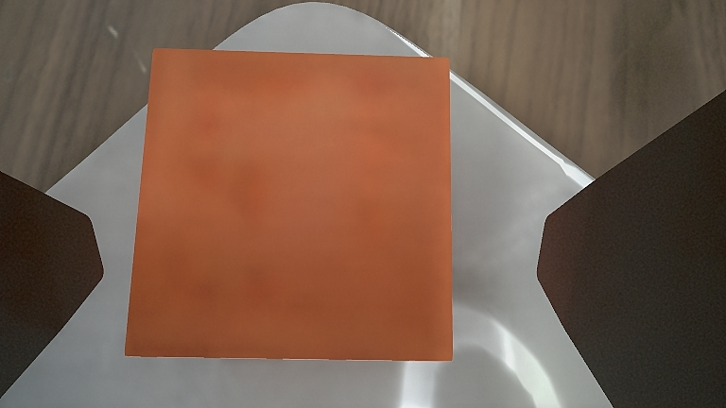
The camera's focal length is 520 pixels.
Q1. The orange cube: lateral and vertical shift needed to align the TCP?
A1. Left 1.1 cm, up 0.9 cm

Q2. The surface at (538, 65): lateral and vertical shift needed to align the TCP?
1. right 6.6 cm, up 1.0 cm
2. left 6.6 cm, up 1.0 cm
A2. 1.

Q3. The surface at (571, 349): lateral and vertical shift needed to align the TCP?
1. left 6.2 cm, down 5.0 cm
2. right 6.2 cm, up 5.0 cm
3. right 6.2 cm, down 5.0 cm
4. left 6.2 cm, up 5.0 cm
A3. 3.

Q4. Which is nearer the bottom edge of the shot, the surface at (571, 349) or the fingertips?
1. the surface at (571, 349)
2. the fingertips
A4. 1.

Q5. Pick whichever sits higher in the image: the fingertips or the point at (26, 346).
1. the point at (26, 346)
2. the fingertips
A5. 2.

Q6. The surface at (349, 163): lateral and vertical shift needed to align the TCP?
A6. Right 0.5 cm, up 1.1 cm

